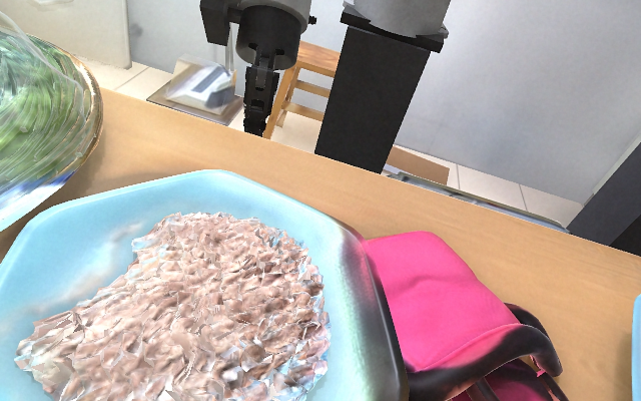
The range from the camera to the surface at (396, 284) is 255 millimetres.
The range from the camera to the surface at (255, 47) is 473 millimetres.
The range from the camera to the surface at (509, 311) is 257 millimetres.
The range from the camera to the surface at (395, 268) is 265 millimetres.
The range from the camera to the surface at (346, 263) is 254 millimetres.
